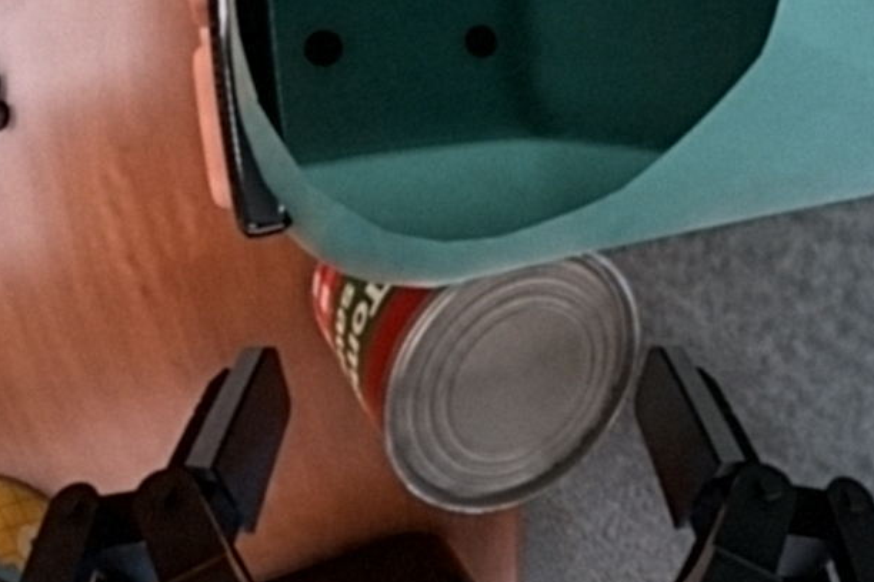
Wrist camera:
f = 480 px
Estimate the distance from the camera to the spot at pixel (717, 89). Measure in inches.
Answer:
About 3.6 inches.
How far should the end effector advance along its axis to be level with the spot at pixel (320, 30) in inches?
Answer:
That'd be 2.6 inches.
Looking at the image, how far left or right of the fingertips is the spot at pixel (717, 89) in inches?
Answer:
2.3 inches right, more or less.
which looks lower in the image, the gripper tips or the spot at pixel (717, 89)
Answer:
The gripper tips are lower in the image.
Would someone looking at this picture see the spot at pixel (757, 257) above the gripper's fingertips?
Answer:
Yes.
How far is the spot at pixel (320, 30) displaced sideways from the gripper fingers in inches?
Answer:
Approximately 1.7 inches left.
